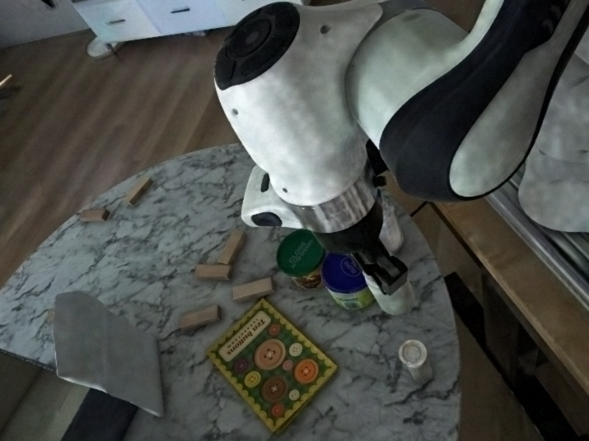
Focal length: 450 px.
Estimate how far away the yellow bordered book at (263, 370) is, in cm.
68.5
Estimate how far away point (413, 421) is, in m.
0.611
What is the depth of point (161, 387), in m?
0.765
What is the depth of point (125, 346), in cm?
72.1
